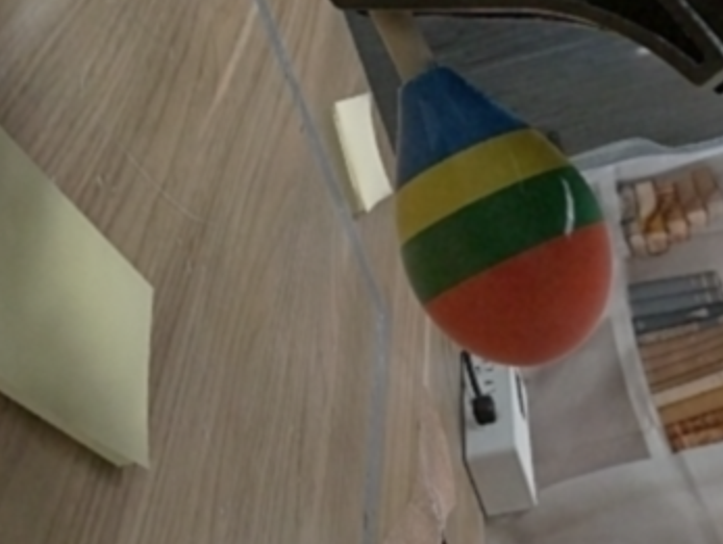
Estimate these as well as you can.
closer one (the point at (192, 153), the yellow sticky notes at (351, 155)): The point at (192, 153)
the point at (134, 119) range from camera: 43.6 centimetres
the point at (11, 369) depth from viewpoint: 30.4 centimetres
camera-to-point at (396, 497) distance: 70.5 centimetres
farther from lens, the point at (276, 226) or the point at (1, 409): The point at (276, 226)
